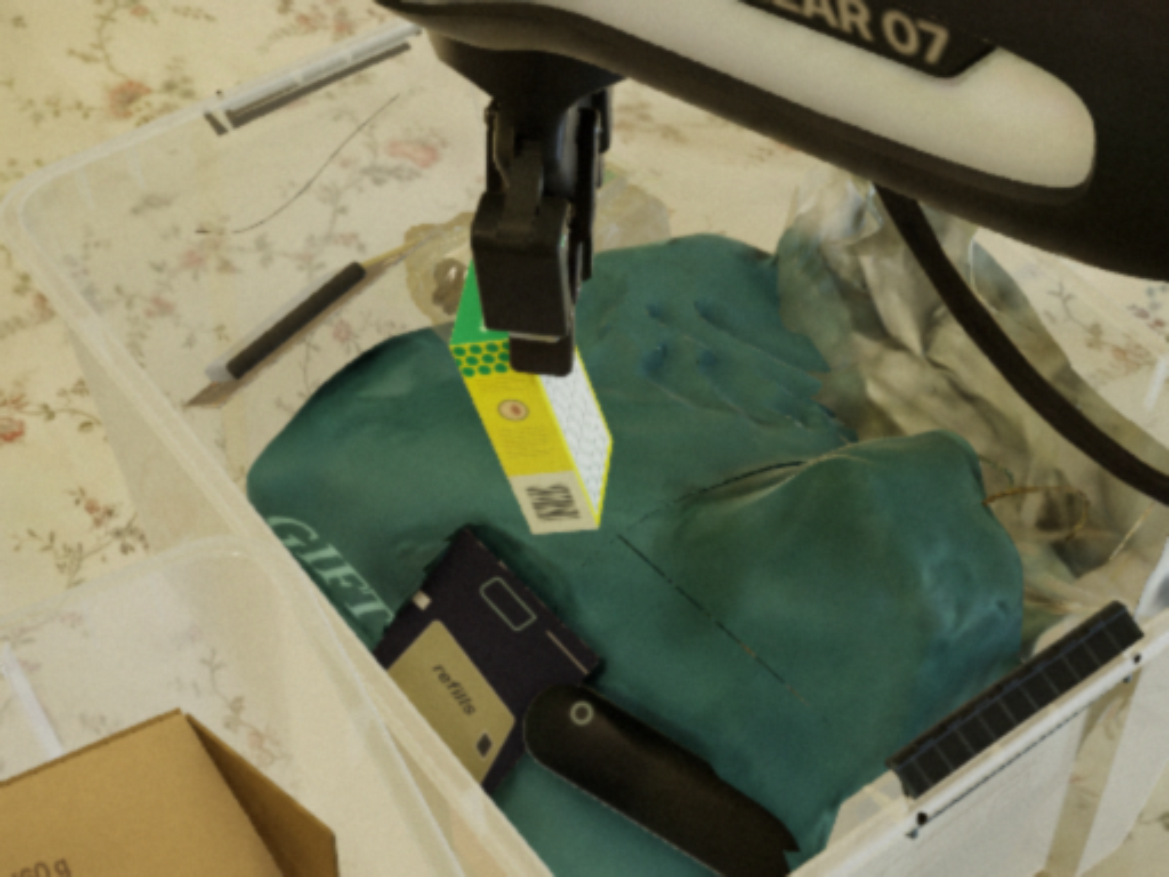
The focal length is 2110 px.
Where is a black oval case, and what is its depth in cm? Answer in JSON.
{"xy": [656, 782], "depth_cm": 89.9}
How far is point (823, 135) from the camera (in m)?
0.382
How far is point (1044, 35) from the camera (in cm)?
33.6
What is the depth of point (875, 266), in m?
1.033
